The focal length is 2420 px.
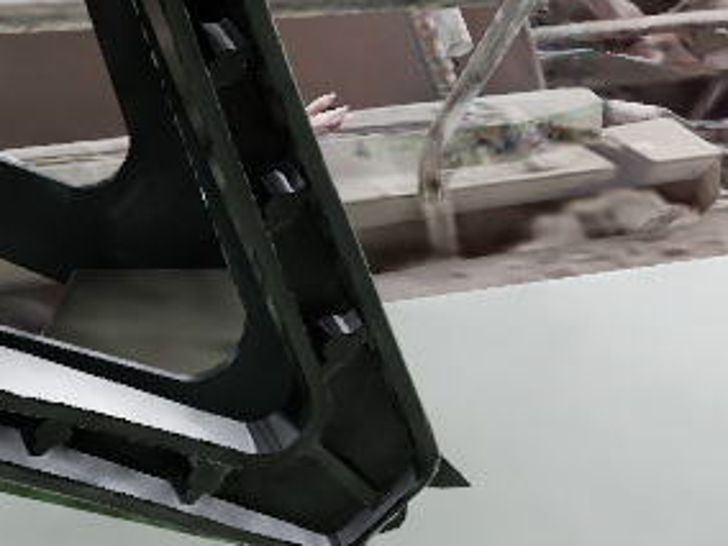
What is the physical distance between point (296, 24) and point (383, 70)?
0.064 metres

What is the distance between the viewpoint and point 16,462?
0.187m

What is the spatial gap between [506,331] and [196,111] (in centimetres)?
14.2

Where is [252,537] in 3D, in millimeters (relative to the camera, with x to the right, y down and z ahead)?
(-9, 22, 199)

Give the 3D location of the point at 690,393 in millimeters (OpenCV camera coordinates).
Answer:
(40, 15, 296)

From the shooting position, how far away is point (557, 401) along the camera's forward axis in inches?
11.57

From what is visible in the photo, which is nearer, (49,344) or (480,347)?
(49,344)

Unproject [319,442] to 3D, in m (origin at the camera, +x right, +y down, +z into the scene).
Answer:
(-0.004, 0.014, 0.199)

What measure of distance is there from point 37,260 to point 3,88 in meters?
1.249

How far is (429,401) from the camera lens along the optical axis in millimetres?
294

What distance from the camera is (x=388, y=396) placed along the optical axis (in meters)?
0.202

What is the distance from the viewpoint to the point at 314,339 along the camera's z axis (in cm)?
19.8

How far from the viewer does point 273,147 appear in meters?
0.190

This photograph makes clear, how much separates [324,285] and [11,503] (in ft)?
0.272

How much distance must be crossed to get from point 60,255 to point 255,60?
64mm

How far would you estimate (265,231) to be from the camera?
18.5cm

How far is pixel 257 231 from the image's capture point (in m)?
0.185

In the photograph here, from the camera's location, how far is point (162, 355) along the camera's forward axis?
0.223 meters

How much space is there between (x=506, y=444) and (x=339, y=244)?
98 millimetres
